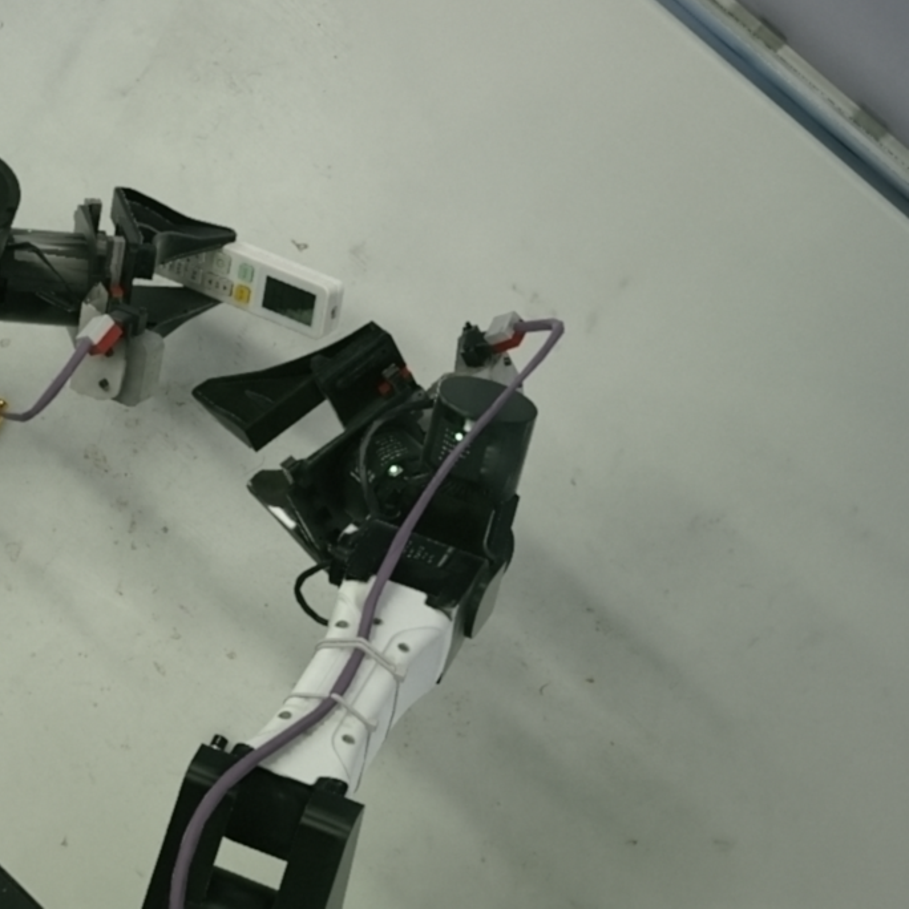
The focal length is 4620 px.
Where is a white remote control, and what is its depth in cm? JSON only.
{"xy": [257, 286], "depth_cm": 282.2}
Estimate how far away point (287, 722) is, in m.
2.39
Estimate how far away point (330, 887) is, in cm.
233.5
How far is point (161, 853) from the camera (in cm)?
235.7
